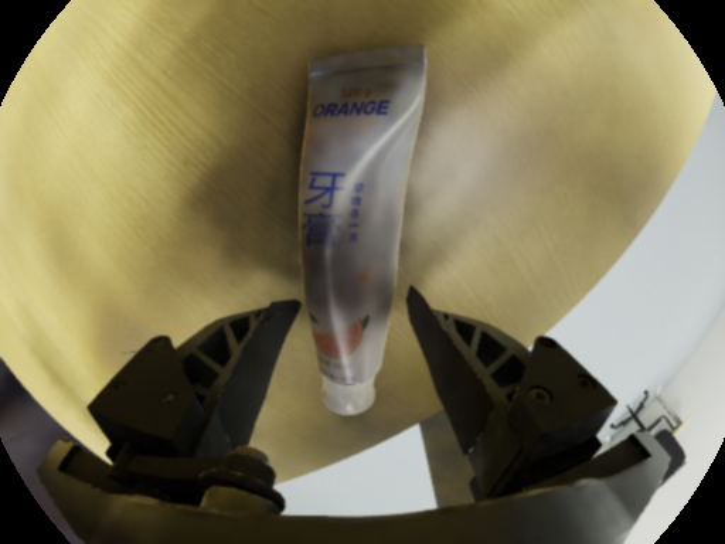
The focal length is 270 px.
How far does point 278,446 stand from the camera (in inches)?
8.23

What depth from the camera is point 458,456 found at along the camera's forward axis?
0.199 meters

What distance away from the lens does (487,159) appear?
115 millimetres

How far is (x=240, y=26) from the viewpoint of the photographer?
8.1cm

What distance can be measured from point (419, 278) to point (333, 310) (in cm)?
5.2

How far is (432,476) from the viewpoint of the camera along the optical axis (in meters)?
0.202

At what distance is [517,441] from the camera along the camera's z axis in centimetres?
4.2

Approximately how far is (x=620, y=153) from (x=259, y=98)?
0.213 meters

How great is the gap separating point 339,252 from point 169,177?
9.8 cm

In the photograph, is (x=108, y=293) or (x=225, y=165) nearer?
(x=225, y=165)

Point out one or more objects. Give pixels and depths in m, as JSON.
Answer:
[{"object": "toothpaste tube", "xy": [366, 170], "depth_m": 0.091}]

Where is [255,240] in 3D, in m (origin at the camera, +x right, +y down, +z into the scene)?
(-0.052, -0.016, 0.127)

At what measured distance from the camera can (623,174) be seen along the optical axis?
4.55 inches

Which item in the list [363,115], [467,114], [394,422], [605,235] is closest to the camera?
[363,115]

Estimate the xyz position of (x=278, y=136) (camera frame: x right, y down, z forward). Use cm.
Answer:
(-3.7, -6.0, 10.7)

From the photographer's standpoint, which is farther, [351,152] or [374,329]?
[374,329]

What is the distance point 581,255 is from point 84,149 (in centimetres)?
32.3

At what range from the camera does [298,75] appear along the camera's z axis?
0.314 ft
